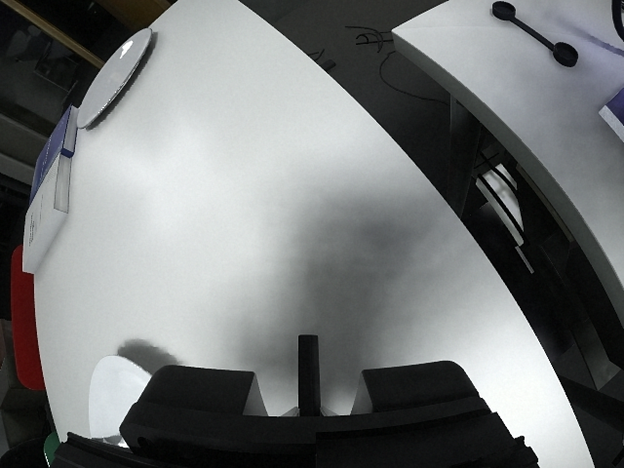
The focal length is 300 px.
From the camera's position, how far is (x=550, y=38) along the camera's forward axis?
15.8cm

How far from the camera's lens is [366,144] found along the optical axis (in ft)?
0.746

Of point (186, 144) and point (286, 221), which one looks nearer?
point (286, 221)

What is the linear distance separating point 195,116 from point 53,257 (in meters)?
0.444

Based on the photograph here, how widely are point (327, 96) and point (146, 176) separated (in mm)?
250

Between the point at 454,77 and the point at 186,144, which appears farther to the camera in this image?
the point at 186,144

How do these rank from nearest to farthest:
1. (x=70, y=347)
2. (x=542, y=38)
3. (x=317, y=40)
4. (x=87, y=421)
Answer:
(x=542, y=38) < (x=87, y=421) < (x=70, y=347) < (x=317, y=40)

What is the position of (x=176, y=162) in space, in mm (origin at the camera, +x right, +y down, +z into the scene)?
(-160, -85, 319)

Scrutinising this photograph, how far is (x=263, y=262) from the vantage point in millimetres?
237

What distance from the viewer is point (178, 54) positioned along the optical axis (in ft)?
1.355

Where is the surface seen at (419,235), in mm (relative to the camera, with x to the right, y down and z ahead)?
(74, 1, 194)

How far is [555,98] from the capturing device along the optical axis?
0.152m

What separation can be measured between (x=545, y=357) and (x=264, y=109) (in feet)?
1.057

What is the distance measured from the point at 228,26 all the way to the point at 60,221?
19.04 inches

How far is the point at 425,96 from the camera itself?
1.014m

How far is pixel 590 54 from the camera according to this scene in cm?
14.0

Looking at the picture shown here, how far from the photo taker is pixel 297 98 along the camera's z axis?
0.269 m
